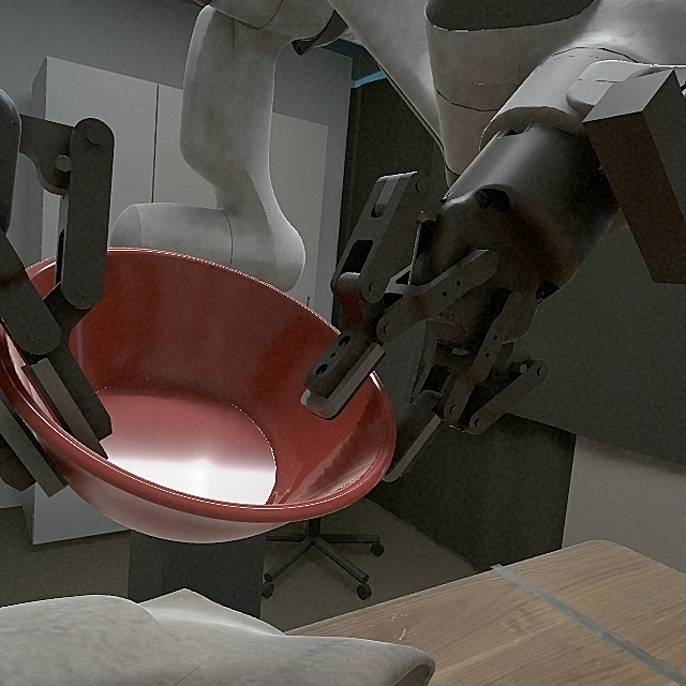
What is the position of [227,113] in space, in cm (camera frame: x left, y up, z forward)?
(13.5, 26.9, 69.3)

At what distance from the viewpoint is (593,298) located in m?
1.989

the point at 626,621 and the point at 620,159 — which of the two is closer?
the point at 620,159

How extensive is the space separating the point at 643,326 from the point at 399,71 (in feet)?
5.322

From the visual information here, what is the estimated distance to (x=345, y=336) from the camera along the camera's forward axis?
0.255 meters

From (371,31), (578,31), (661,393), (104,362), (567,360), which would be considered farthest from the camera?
(567,360)

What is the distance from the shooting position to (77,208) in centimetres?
18.2

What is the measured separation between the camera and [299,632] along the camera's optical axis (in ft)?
1.812

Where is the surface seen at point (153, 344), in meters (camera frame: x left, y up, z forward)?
(0.093, -0.001, 0.292)

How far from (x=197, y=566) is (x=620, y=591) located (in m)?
0.508

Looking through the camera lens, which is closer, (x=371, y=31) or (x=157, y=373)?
(x=157, y=373)

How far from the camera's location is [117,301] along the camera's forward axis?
27.4 cm

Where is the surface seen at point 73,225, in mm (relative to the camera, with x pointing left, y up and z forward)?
(83, 36, 181)

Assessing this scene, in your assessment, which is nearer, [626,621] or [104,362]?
[104,362]

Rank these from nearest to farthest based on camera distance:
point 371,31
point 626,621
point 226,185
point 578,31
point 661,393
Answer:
1. point 578,31
2. point 371,31
3. point 626,621
4. point 226,185
5. point 661,393

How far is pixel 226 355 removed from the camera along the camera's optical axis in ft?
1.004

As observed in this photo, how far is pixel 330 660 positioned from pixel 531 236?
23.9 centimetres

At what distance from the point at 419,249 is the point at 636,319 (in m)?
1.831

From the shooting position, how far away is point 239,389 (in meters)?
0.305

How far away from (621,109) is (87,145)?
0.625 ft

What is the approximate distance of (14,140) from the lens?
17.6 centimetres

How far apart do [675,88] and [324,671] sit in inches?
12.01

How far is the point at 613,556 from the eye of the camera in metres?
0.773
